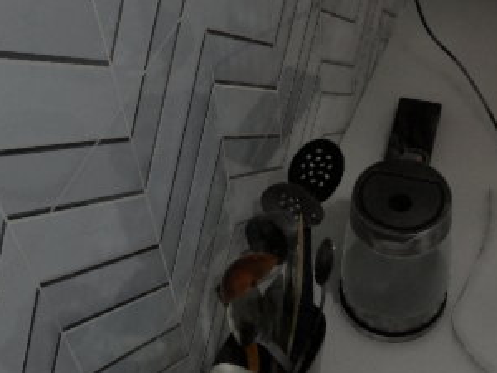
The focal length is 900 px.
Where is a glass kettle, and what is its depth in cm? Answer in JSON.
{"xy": [405, 237], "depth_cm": 107.3}
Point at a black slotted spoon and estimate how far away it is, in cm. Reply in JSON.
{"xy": [300, 158], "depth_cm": 104.9}
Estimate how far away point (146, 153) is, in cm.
77.4
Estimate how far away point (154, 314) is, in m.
0.90
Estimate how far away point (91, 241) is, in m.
0.72
